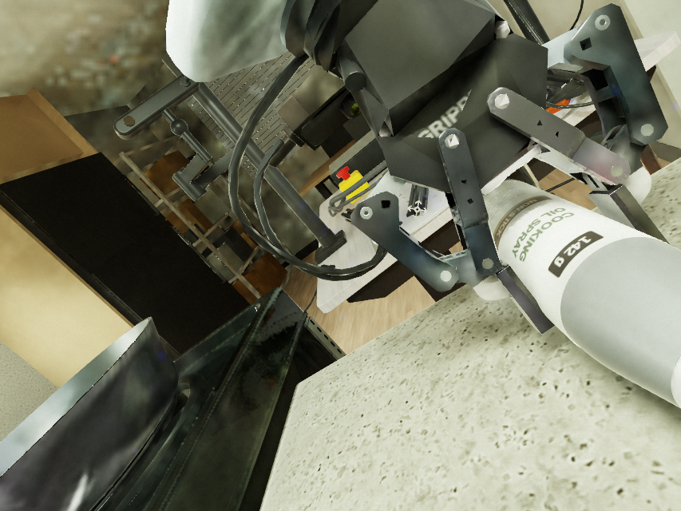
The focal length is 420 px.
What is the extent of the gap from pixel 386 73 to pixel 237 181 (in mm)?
101

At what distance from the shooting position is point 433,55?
16.5 centimetres

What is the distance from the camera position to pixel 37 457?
26.3 cm

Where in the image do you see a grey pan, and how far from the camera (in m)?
(74, 420), 0.280 m

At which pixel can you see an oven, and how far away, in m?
(327, 343), 0.477 m

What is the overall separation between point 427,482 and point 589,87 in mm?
203

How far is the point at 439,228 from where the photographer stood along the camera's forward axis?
2.300ft

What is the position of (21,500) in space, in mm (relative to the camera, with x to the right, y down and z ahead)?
(-196, 150, 260)

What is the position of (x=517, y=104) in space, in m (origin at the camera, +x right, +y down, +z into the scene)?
(0.074, -0.063, 0.176)

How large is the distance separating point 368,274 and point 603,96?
52.7 cm

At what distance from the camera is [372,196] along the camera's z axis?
19.3 cm

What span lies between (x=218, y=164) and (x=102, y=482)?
674 mm

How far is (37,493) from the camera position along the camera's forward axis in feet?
0.872

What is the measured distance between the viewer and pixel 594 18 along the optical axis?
0.558 ft

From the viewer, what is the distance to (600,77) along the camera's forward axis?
0.190 meters

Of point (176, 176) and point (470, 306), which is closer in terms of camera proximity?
point (470, 306)

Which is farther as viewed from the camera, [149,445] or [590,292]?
[149,445]

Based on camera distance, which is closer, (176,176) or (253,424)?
(253,424)

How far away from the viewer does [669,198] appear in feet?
0.810
